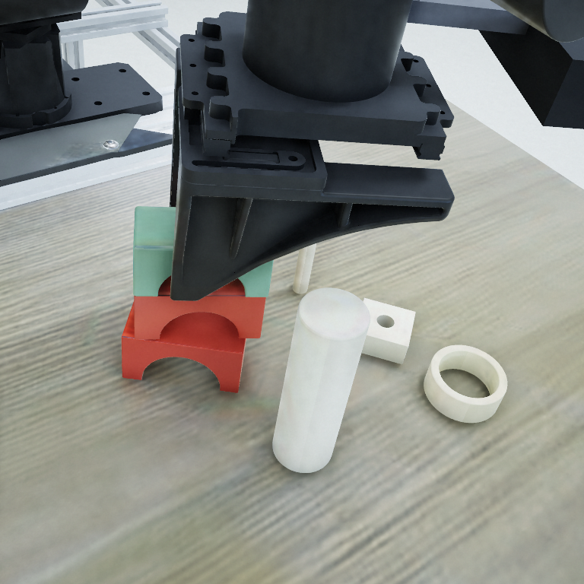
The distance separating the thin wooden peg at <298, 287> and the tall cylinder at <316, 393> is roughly 0.133 m.
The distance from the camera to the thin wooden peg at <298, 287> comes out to 0.423 m.
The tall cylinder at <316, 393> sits 0.298 m from the camera.
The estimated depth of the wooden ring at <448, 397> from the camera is 0.366 m.
